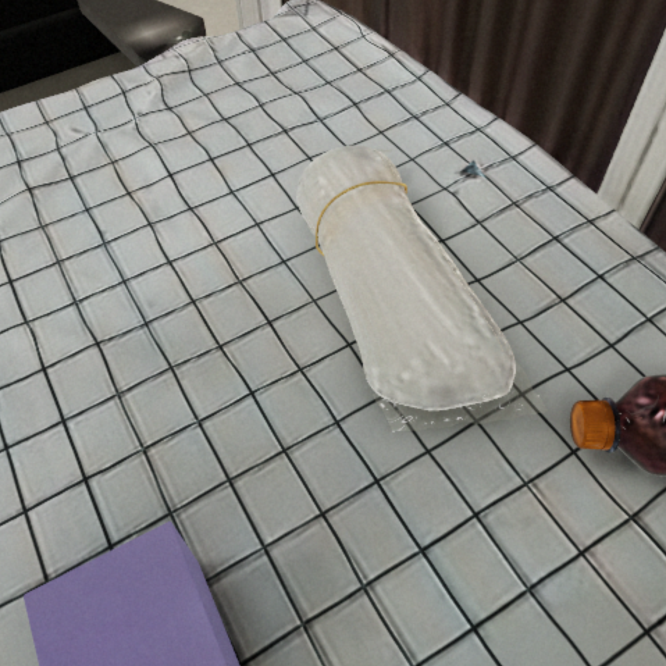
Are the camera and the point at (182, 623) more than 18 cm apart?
Yep
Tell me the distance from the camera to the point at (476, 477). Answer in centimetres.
38
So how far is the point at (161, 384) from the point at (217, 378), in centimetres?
4
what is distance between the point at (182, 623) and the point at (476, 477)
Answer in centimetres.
19
